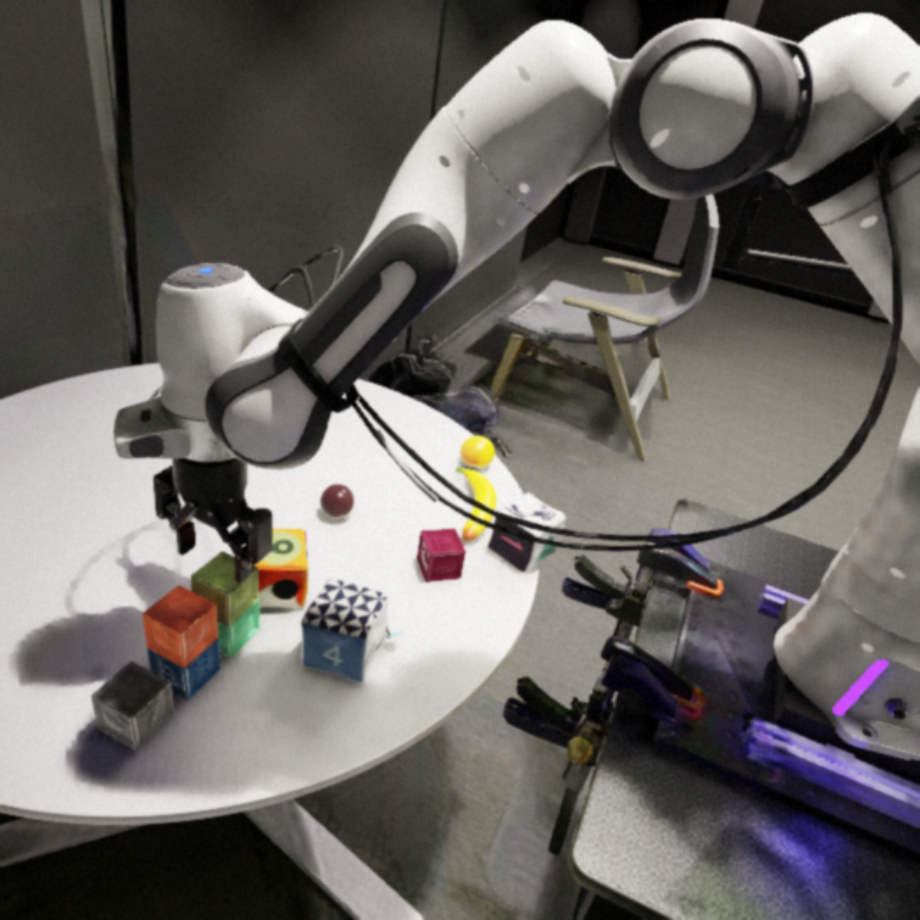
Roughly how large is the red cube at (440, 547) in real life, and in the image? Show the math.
Actual size ≈ 7.4 cm
Edges: (439, 529), (443, 580)
Apparent size = √((443 - 439)² + (580 - 529)²) = 51 px
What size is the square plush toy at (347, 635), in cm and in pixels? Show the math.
Actual size ≈ 10.8 cm
Edges: (336, 675), (363, 586)
Apparent size = √((363 - 336)² + (675 - 586)²) = 93 px
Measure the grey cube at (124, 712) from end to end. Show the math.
Actual size ≈ 8.1 cm
Edges: (105, 732), (160, 676)
Apparent size = √((160 - 105)² + (732 - 676)²) = 78 px
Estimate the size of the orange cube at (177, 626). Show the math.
Actual size ≈ 8.1 cm
Edges: (152, 650), (208, 600)
Apparent size = √((208 - 152)² + (650 - 600)²) = 75 px
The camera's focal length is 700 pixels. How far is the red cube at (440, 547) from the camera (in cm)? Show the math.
Depth = focal length · actual size / apparent size = 700 · 7.4 / 51 = 101.6 cm
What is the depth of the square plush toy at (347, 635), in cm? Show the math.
Depth = focal length · actual size / apparent size = 700 · 10.8 / 93 = 81.3 cm
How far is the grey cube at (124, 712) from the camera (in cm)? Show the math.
Depth = focal length · actual size / apparent size = 700 · 8.1 / 78 = 72.7 cm
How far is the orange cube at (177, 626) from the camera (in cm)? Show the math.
Depth = focal length · actual size / apparent size = 700 · 8.1 / 75 = 75.6 cm
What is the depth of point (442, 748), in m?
1.626
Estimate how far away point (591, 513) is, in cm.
251.7
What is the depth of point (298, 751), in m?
0.758
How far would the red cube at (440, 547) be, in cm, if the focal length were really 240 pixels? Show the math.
Depth = focal length · actual size / apparent size = 240 · 7.4 / 51 = 34.8 cm
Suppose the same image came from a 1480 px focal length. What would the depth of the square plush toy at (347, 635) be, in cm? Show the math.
Depth = focal length · actual size / apparent size = 1480 · 10.8 / 93 = 171.9 cm
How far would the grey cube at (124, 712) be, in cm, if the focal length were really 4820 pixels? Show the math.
Depth = focal length · actual size / apparent size = 4820 · 8.1 / 78 = 500.5 cm
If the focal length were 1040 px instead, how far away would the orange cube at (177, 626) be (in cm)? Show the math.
Depth = focal length · actual size / apparent size = 1040 · 8.1 / 75 = 112.3 cm
